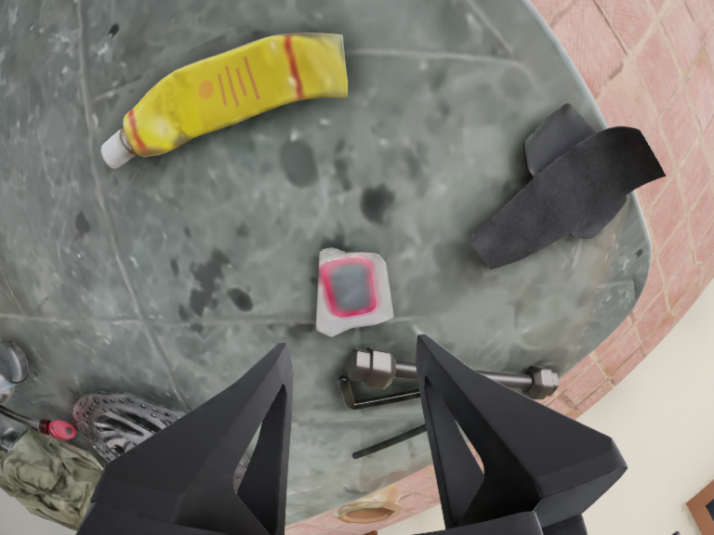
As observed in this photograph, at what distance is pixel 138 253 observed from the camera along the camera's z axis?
13.3 cm

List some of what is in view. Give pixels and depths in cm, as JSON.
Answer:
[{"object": "brake disc", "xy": [131, 406], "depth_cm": 17.6}, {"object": "short hex key", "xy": [407, 397], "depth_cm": 17.5}, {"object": "black sandpaper strip", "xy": [601, 172], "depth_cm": 11.9}, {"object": "yellow tube", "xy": [249, 74], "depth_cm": 9.7}]

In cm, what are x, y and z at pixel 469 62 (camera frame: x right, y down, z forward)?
(4.1, -7.5, 10.2)

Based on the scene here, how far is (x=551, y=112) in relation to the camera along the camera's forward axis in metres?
0.111

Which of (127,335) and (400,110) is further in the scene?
(127,335)

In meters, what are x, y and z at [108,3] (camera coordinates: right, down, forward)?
(-0.099, -0.106, 0.077)

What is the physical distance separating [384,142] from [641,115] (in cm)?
126.9

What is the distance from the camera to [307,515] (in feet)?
0.882

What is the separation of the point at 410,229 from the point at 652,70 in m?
1.335

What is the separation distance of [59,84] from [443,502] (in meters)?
0.216

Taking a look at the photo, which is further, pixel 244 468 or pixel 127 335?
pixel 244 468

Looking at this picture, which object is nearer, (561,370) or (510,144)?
(510,144)

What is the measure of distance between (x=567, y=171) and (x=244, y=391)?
0.470 feet

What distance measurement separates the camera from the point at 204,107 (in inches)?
3.99

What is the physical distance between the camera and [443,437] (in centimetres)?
9.0

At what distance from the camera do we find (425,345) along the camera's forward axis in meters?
0.099

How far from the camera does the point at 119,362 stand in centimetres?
16.8

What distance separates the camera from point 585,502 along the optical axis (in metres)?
0.040
